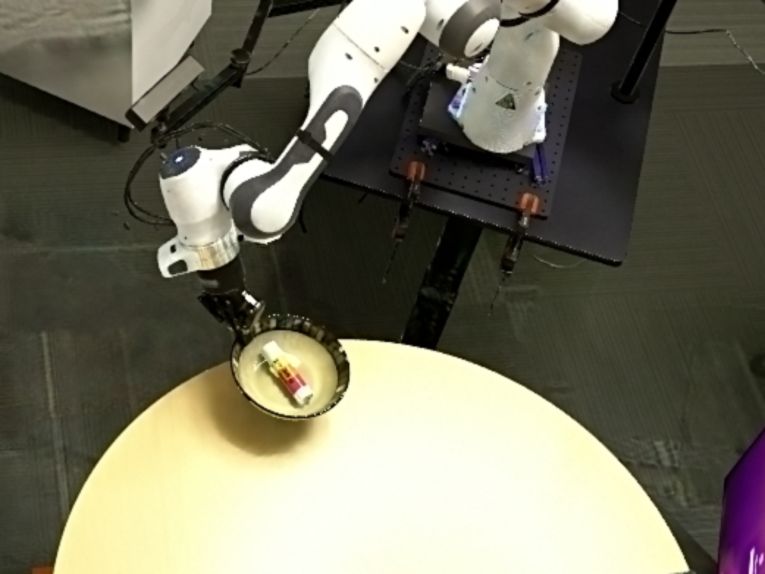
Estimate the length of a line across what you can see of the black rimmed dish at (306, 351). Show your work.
Physical size ≈ 19.7 cm
Opposite edges: (230, 367), (349, 367)
Apparent size = 349 - 230 = 119 px
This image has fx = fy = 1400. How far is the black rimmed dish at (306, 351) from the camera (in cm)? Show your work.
Depth = focal length · physical size / apparent size = 1400 · 19.7 / 119 = 231.8 cm
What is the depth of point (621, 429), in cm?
329.6
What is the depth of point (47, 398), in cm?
316.2
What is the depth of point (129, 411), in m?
3.168
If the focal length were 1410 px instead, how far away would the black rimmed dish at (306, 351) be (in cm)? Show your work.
Depth = focal length · physical size / apparent size = 1410 · 19.7 / 119 = 233.4 cm
